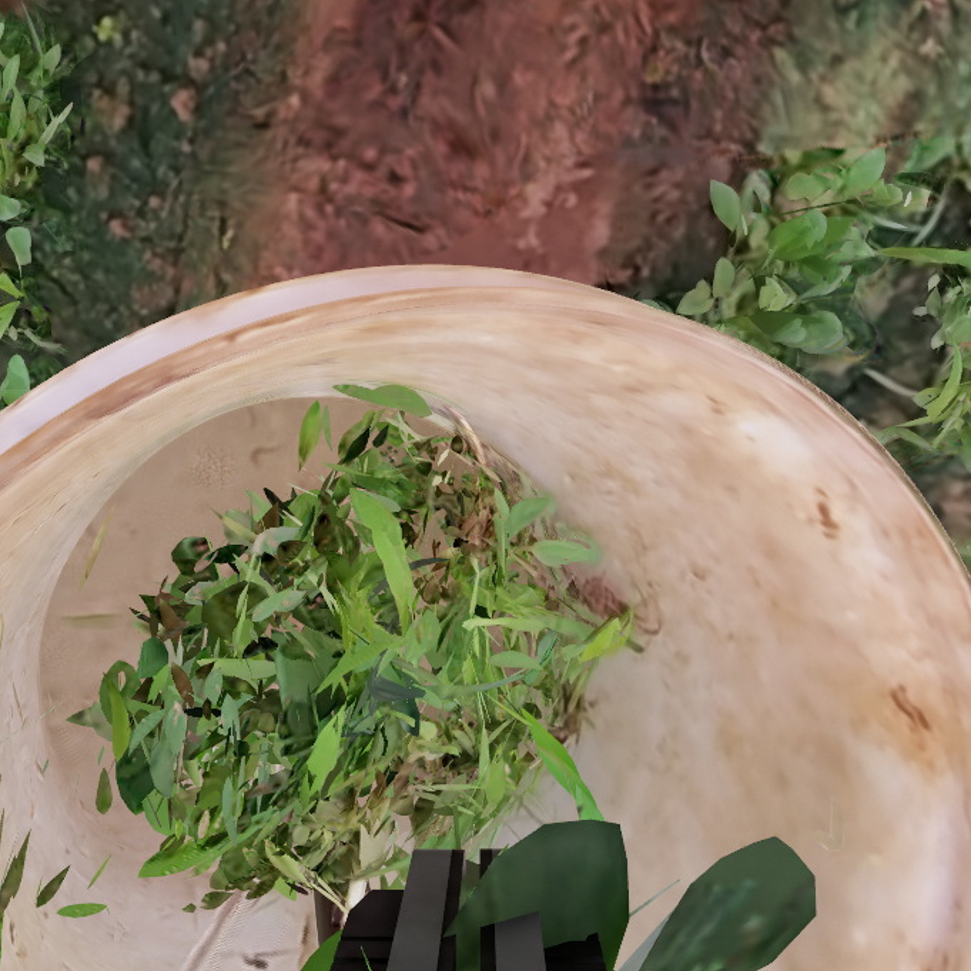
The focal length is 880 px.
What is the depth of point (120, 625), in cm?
37.4
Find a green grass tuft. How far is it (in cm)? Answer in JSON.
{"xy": [565, 766], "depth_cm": 33.4}
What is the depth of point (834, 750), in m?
0.255
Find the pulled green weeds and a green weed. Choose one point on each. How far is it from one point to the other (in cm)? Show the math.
Pulled green weeds: at (218, 665), depth ≈ 34.4 cm
Green weed: at (716, 908), depth ≈ 11.7 cm
Difference across the image ≈ 13.7 cm
Depth difference = 34.4 - 11.7 = 22.7 cm
Straight-line distance = √(difference across the image² + depth difference²) = √(13.7² + 22.7²) = 26.5 cm
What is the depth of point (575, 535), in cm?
36.2
